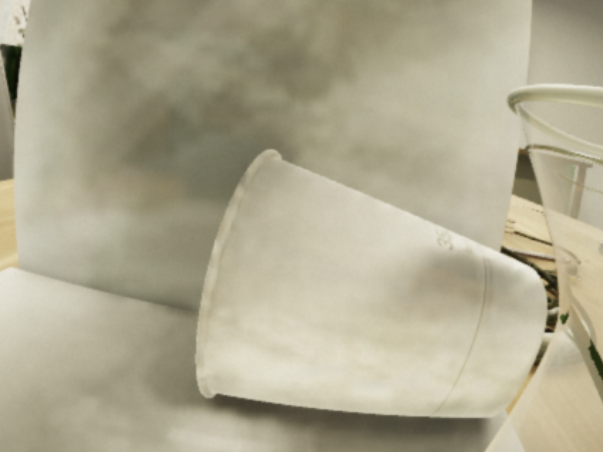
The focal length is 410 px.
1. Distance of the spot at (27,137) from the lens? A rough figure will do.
The picture puts the spot at (27,137) at a depth of 21cm.
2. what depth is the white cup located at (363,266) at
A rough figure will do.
The depth of the white cup located at (363,266) is 12cm.
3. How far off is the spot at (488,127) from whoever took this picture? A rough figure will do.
The estimated depth of the spot at (488,127) from the camera is 17cm.
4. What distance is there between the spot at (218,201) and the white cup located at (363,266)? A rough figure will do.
The straight-line distance between the spot at (218,201) and the white cup located at (363,266) is 10cm.
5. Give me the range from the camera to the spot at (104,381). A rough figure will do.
The estimated depth of the spot at (104,381) from the camera is 14cm.
